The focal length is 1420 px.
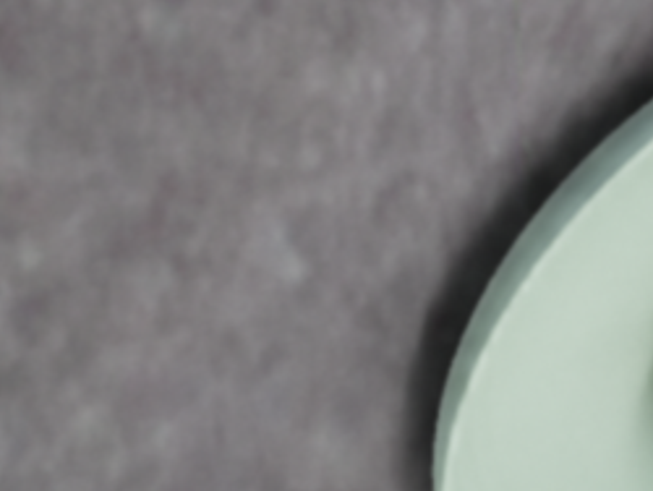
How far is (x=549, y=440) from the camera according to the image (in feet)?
1.195

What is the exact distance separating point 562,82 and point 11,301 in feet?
0.412

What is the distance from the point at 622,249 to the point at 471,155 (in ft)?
0.163

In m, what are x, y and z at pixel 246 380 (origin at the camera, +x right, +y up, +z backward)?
(-0.018, -0.031, -0.321)

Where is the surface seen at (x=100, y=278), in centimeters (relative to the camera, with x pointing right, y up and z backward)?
(-4.7, -0.7, -29.0)

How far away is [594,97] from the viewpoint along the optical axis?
31.3cm

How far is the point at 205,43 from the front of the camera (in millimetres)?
269

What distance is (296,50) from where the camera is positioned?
0.910 ft

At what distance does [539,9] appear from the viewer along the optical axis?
0.294m

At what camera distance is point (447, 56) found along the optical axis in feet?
0.958

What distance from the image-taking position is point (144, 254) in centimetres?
29.1

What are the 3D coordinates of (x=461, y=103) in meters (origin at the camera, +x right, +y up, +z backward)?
(0.028, 0.030, -0.300)

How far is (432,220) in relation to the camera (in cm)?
31.6

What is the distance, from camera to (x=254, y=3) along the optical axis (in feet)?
0.880
